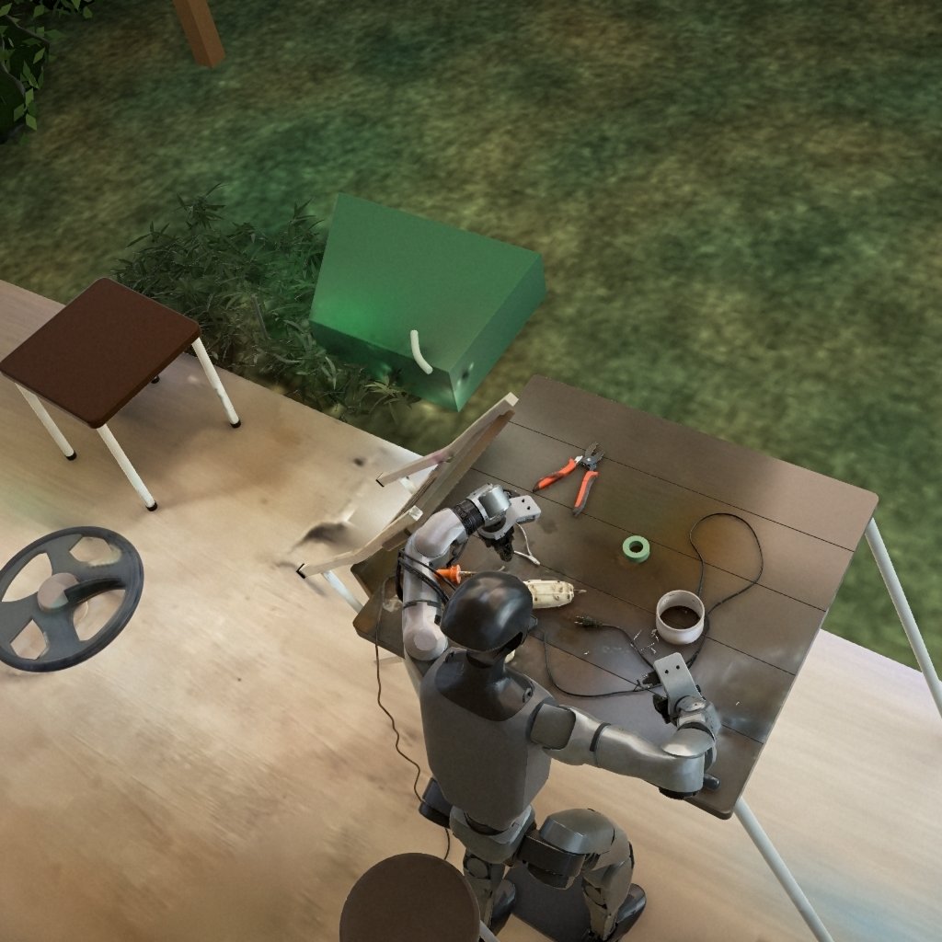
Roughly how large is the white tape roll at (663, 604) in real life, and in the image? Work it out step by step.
Physical size ≈ 10.0 cm
Edge pixels: (680, 590), (680, 644)
Size in the image = 644 - 590 = 54 px
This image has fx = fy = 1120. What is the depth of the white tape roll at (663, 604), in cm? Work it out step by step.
Depth = focal length × physical size / size in the image = 1120 × 10.0 / 54 = 207.4 cm
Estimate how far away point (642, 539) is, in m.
2.19
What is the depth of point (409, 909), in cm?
219.6
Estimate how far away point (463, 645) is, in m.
1.61
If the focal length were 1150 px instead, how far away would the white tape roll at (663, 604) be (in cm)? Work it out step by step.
Depth = focal length × physical size / size in the image = 1150 × 10.0 / 54 = 213.0 cm
